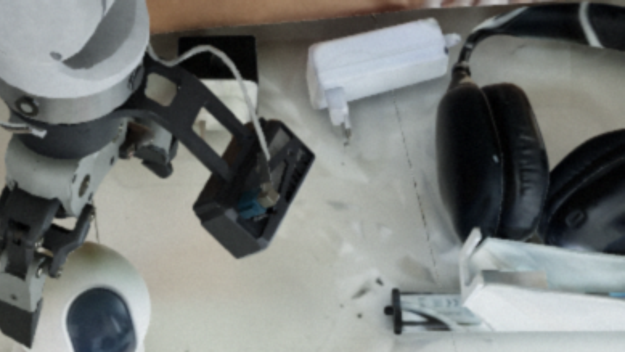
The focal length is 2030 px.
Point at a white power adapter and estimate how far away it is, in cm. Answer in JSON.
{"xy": [375, 58], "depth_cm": 131.2}
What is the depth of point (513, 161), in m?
1.241
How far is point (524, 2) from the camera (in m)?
1.351
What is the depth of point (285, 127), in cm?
102.7
